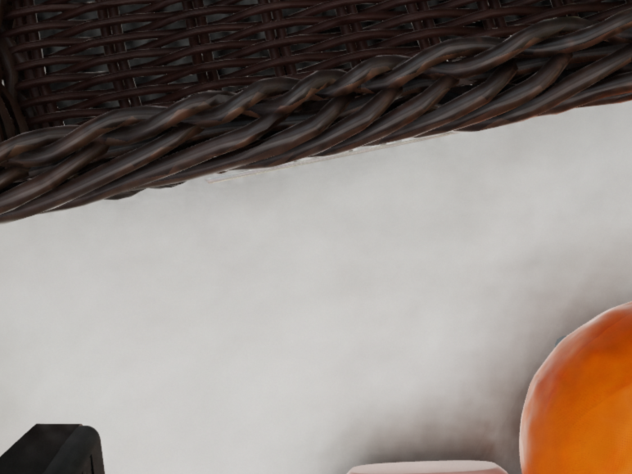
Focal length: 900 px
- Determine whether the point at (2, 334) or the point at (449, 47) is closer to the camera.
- the point at (449, 47)
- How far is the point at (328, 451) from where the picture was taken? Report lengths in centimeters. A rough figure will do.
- 26 centimetres
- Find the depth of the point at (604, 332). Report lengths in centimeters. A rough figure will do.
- 21 centimetres
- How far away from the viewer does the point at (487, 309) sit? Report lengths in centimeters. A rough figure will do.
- 26 centimetres
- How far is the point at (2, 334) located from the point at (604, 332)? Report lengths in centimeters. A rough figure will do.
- 17 centimetres
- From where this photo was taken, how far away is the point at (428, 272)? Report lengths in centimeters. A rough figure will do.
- 26 centimetres
